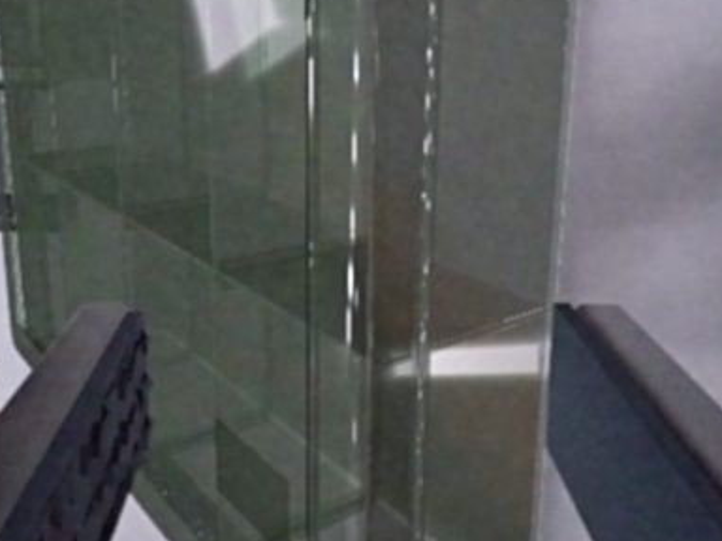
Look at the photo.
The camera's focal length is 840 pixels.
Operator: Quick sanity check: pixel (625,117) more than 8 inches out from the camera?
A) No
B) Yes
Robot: A) No
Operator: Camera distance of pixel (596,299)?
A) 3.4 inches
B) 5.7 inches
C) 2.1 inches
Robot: B) 5.7 inches
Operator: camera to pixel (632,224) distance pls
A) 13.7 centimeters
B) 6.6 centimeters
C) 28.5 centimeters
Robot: A) 13.7 centimeters
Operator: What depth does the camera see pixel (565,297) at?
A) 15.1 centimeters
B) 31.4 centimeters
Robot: A) 15.1 centimeters
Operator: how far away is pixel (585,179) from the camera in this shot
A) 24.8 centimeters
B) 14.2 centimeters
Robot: B) 14.2 centimeters
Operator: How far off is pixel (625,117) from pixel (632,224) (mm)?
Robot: 17 millimeters
